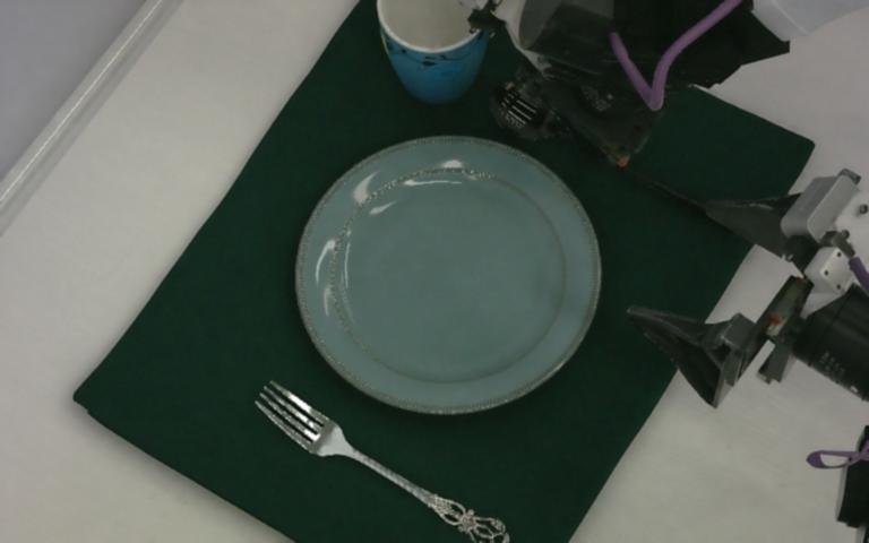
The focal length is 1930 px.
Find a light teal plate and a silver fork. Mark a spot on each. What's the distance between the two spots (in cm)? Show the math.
Light teal plate: at (422, 223), depth ≈ 143.7 cm
Silver fork: at (328, 439), depth ≈ 137.6 cm
Difference in the image plane ≈ 16.9 cm
Depth difference = 143.7 − 137.6 = 6.1 cm
Total distance = √(difference in the image plane² + depth difference²) = √(16.9² + 6.1²) = 18.0 cm
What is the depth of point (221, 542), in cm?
135.5
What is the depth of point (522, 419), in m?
1.38
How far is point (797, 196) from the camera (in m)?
1.17
